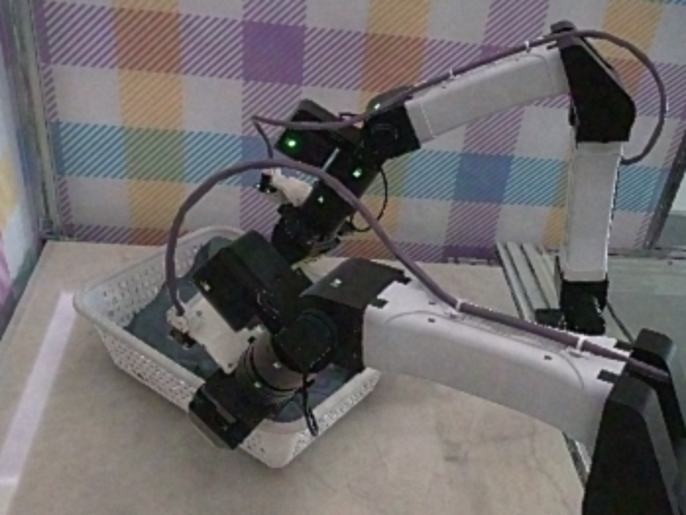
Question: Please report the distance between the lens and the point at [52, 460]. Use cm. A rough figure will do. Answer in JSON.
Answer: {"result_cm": 86}

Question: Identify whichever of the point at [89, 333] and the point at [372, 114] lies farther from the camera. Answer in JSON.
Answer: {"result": "point at [89, 333]"}

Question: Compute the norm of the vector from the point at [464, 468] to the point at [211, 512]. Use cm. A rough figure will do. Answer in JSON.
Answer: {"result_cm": 30}

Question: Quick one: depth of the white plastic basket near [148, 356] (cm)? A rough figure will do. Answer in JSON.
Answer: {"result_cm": 86}

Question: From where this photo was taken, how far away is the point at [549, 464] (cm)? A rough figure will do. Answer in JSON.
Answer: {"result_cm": 92}

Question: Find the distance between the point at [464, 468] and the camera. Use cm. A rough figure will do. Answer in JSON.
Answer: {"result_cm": 90}

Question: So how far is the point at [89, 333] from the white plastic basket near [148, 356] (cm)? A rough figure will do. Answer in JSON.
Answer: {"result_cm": 22}

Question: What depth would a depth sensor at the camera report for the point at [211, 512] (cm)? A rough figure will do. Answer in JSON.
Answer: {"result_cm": 82}

